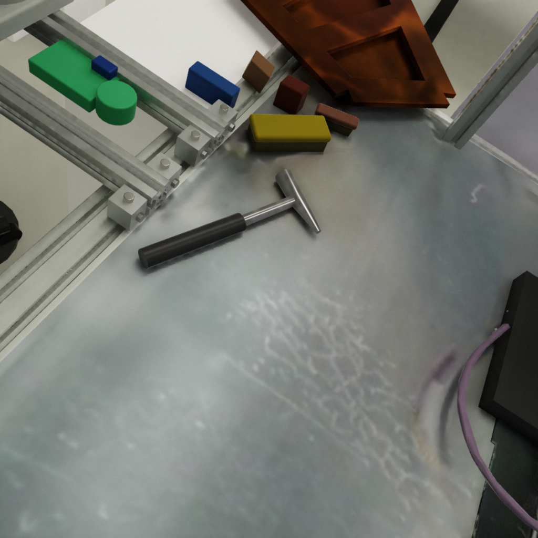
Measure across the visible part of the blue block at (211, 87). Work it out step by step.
Actual size ~ 6.4 cm
Endpoints: (188, 72), (235, 102)
Apparent size = sqrt((235 - 188)**2 + (102 - 72)**2) = 56 px
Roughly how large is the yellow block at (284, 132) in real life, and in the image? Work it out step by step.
Actual size ~ 9.7 cm
Endpoints: (248, 132), (329, 132)
Apparent size = 329 - 248 = 81 px
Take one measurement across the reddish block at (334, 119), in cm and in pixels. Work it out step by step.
Actual size ~ 5.6 cm
Endpoints: (314, 112), (356, 128)
Apparent size = sqrt((356 - 314)**2 + (128 - 112)**2) = 45 px
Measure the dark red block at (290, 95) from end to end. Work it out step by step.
Actual size ~ 4.1 cm
Endpoints: (283, 110), (298, 79)
Apparent size = sqrt((298 - 283)**2 + (110 - 79)**2) = 34 px
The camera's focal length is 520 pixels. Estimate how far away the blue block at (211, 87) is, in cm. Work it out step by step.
Distance = focal length * actual size / apparent size = 520 * 6.4 / 56 = 59.4 cm
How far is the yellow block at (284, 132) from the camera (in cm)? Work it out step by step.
Distance = focal length * actual size / apparent size = 520 * 9.7 / 81 = 62.3 cm
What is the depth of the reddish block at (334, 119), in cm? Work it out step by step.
Distance = focal length * actual size / apparent size = 520 * 5.6 / 45 = 64.7 cm
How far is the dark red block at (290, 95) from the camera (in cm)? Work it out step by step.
Distance = focal length * actual size / apparent size = 520 * 4.1 / 34 = 62.7 cm
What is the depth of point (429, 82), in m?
0.730
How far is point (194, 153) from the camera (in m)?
0.553
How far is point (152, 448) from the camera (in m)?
0.413
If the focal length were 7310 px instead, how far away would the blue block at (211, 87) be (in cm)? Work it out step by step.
Distance = focal length * actual size / apparent size = 7310 * 6.4 / 56 = 835.4 cm
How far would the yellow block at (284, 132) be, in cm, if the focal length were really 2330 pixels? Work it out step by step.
Distance = focal length * actual size / apparent size = 2330 * 9.7 / 81 = 279.0 cm
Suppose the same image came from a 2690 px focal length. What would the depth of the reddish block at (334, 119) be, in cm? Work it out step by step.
Distance = focal length * actual size / apparent size = 2690 * 5.6 / 45 = 334.8 cm
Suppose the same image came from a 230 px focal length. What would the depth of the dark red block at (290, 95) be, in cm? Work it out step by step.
Distance = focal length * actual size / apparent size = 230 * 4.1 / 34 = 27.7 cm
